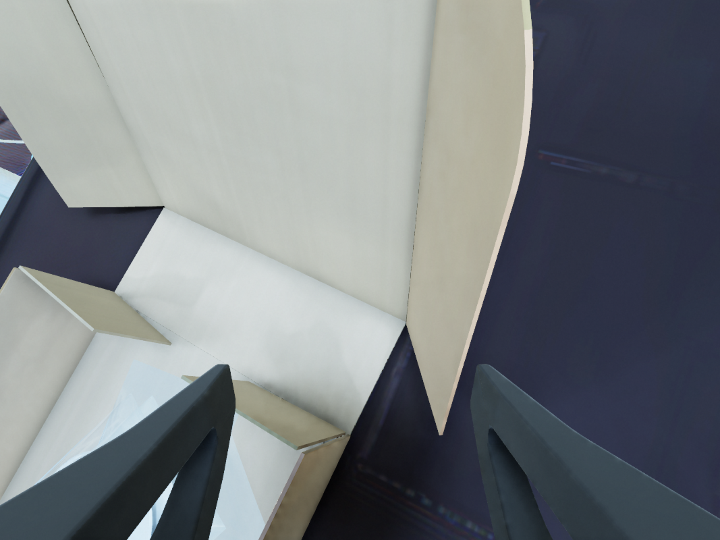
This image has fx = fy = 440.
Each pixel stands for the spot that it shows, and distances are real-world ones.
Quick check: how far is the spot at pixel (308, 231) from the spot at pixel (370, 181)?
Answer: It's about 65 mm.
In three-dimensional space, how far apart are the spot at pixel (318, 507) and the spot at pixel (640, 42)?
Answer: About 334 mm.
Please determine how far apart the spot at pixel (14, 111) and the spot at pixel (273, 264) are.
Answer: That's roughly 179 mm.
Figure out whether the spot at pixel (273, 264) or the spot at pixel (318, 507) is nearer the camera.
Answer: The spot at pixel (318, 507) sits closer.
Compute the depth of the spot at pixel (308, 231) in camera coordinates.
Answer: Depth: 250 mm.
